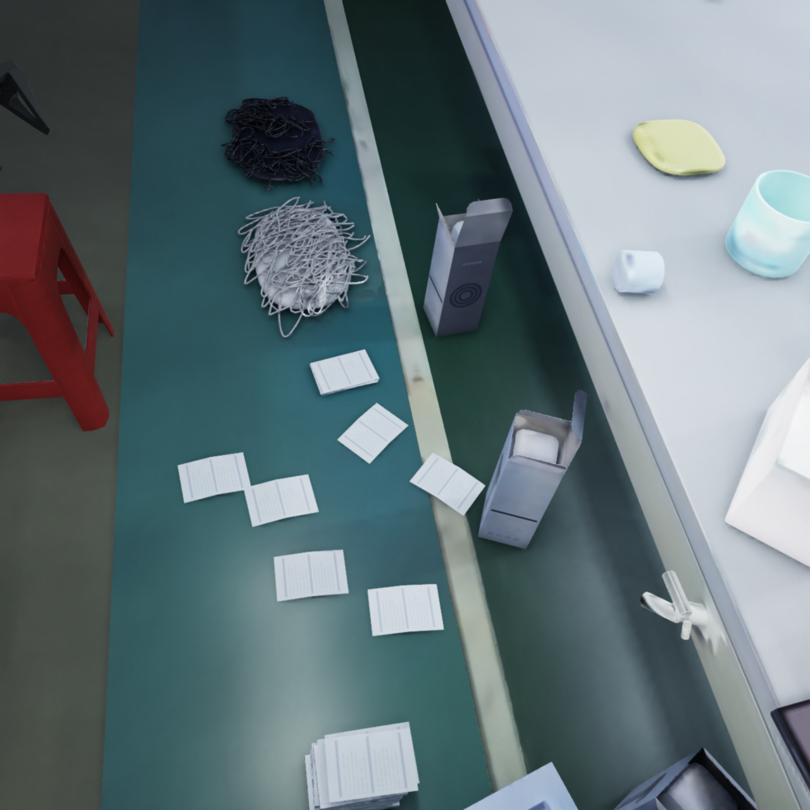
Side to side, the width of the white leaflet at x=328, y=566 is about 0.056 m.
The actual length of the white leaflet at x=328, y=566 is close to 0.084 m.
The object referred to as the white printed paper at x=376, y=752 is roughly 0.084 m long.
The distance from the camera to the turquoise cup comes out to 0.599 m.
